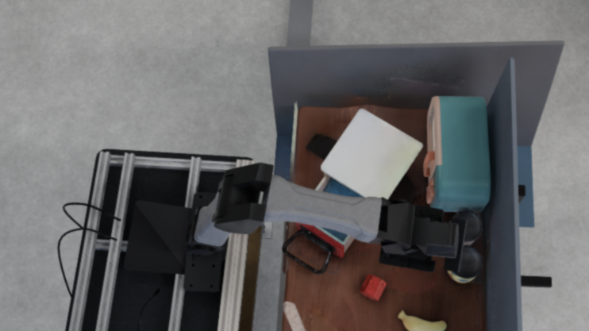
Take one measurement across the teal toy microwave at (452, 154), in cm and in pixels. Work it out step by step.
Real size ≈ 12.0 cm
Endpoints: (427, 154), (488, 154)
Size in the image = 488 - 427 = 61 px
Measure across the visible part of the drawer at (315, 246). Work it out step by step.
Real size ≈ 8.7 cm
Endpoints: (304, 267), (325, 230)
Size in the image = √((325 - 304)² + (267 - 230)²) = 43 px
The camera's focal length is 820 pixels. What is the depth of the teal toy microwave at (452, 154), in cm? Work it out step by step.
Depth = focal length · real size / size in the image = 820 · 12.0 / 61 = 161.3 cm
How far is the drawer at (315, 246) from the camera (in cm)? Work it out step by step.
Depth = focal length · real size / size in the image = 820 · 8.7 / 43 = 165.9 cm
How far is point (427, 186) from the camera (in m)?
1.697
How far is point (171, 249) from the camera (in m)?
1.647
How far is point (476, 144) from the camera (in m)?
1.603
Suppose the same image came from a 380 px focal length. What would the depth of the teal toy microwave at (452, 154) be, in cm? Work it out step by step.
Depth = focal length · real size / size in the image = 380 · 12.0 / 61 = 74.8 cm
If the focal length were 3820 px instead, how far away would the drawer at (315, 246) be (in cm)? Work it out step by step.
Depth = focal length · real size / size in the image = 3820 · 8.7 / 43 = 772.9 cm
